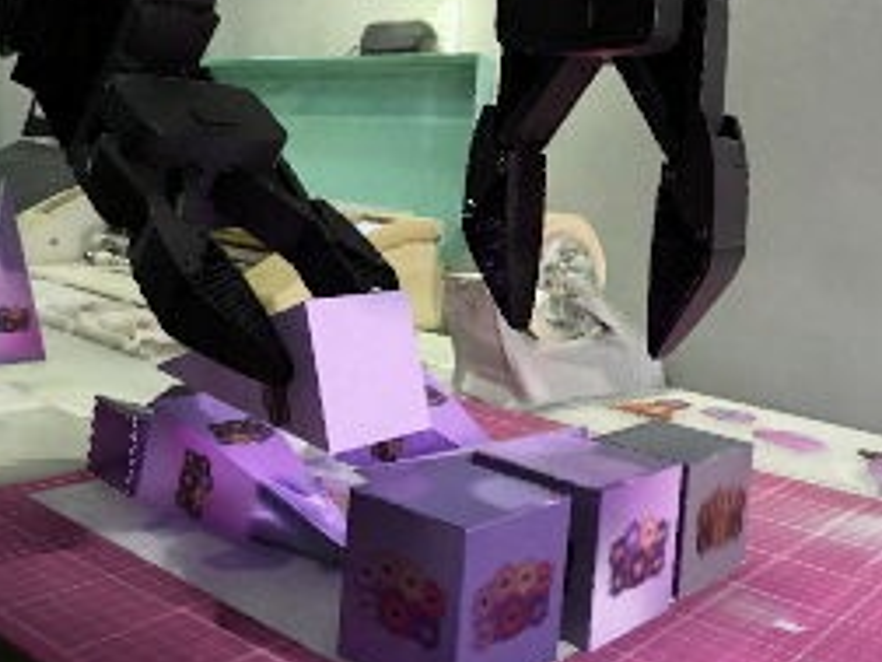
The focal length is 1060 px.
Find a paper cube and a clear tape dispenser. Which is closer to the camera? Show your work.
Paper cube: pixel (477, 541), depth: about 35.7 cm
Clear tape dispenser: pixel (526, 369), depth: about 82.5 cm
Comparison: 35.7 < 82.5
Closer: paper cube
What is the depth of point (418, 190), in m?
1.090
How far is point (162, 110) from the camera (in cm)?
47.0
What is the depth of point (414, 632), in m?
0.368
